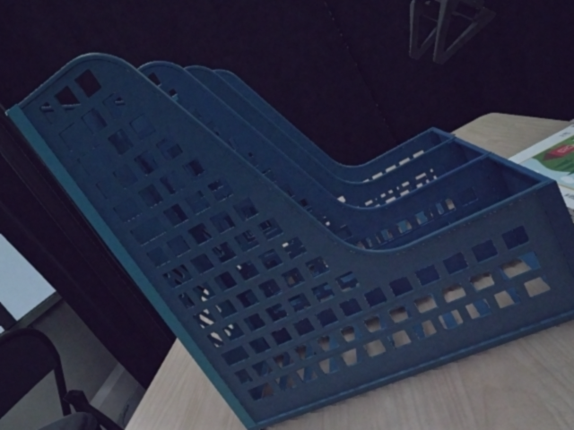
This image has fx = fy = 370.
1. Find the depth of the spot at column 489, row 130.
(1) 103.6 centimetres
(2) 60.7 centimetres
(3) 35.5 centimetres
(2) 60.7 centimetres
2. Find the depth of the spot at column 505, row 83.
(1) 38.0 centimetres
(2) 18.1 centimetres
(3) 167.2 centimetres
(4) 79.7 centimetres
(3) 167.2 centimetres
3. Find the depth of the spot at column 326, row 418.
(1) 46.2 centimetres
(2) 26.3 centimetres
(2) 26.3 centimetres
